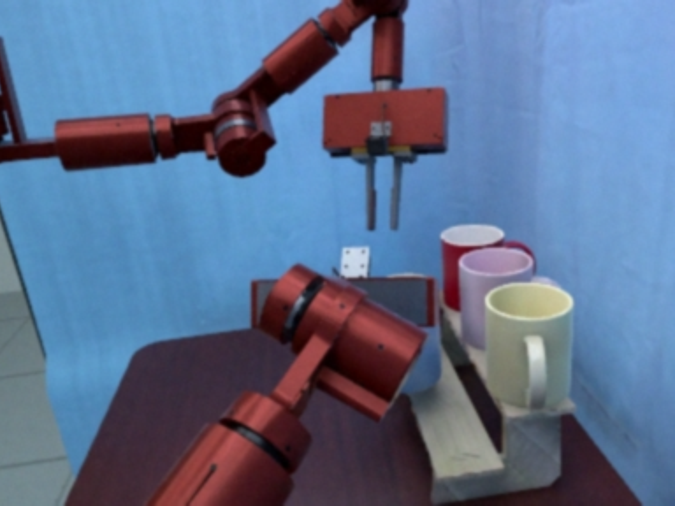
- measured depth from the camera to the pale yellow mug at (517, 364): 544 mm
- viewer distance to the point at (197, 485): 286 mm
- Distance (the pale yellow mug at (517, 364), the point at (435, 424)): 144 mm
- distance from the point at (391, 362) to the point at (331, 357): 36 mm
